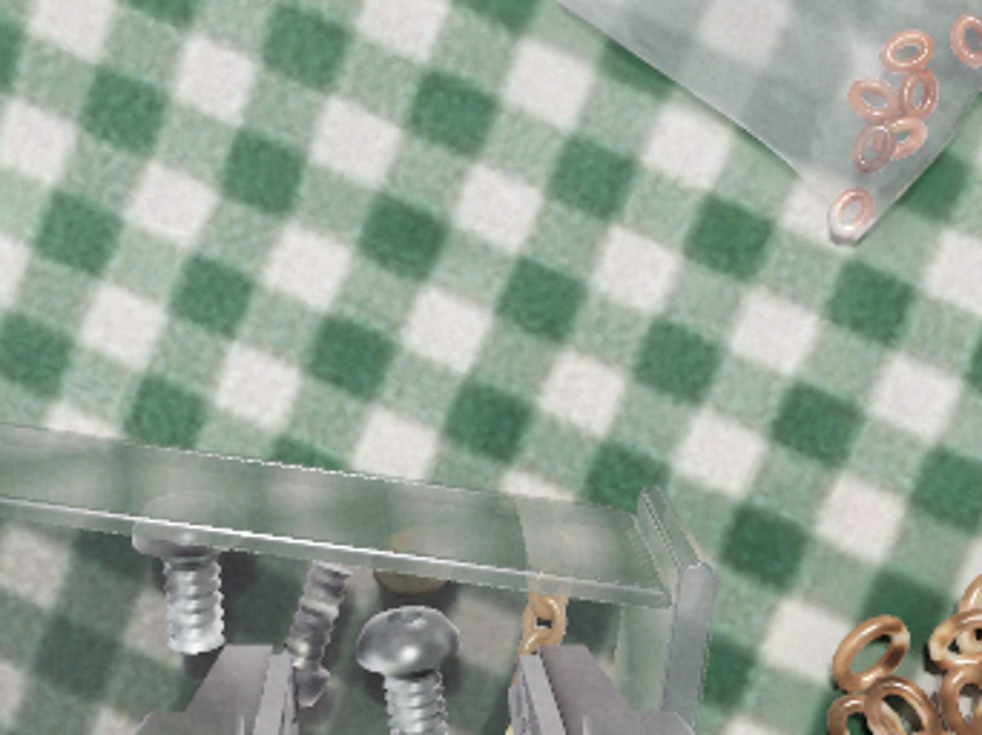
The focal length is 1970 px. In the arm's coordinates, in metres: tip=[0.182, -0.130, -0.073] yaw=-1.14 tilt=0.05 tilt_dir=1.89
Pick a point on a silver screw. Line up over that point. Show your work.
Silver screw: at (397, 641)
Where the gripper would land: (411, 677)
Error right in the image ≈ -0.001 m
Error up in the image ≈ 0.004 m
Image right, in the arm's axes = (cos(yaw), sin(yaw)) = (cos(-1.14), sin(-1.14)) = (0.418, -0.909)
Image up, in the arm's axes = (-sin(yaw), cos(yaw)) = (0.909, 0.418)
Move = error right × image right + error up × image up = -0.001 × (0.418, -0.909) + 0.004 × (0.909, 0.418) = (0.003, 0.003) m
Target = tip + move = (0.182, -0.130) + (0.003, 0.003) = (0.185, -0.127) m
Distance to move = √(0.003² + 0.003²) = 0.004 m
Lined up before moving (within 0.02 m)? 0.004 < 0.02, so yes
